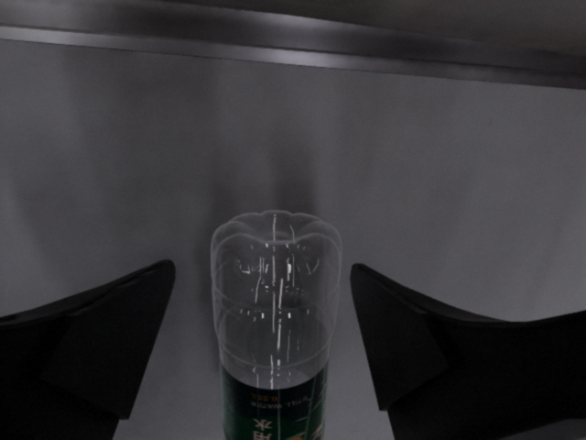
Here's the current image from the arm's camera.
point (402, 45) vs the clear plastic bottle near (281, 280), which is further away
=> point (402, 45)
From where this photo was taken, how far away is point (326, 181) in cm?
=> 17.0 centimetres
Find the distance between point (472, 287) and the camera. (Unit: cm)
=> 22.3 centimetres
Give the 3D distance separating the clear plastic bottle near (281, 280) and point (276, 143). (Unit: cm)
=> 8.0 centimetres
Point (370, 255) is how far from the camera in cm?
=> 19.4 centimetres
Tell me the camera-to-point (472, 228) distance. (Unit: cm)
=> 20.3 centimetres
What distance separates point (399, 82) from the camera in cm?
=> 15.8 centimetres
